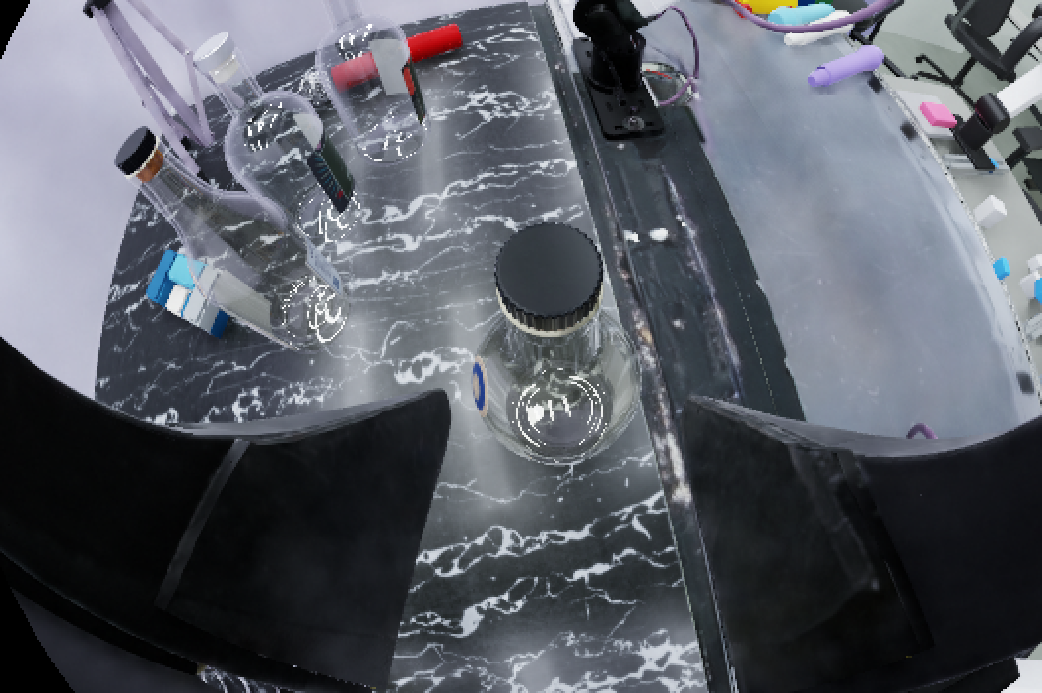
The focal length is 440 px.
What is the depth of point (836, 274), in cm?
40.6
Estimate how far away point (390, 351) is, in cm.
36.1
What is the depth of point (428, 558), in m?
0.299
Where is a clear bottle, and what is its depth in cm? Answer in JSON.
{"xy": [544, 398], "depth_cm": 17.3}
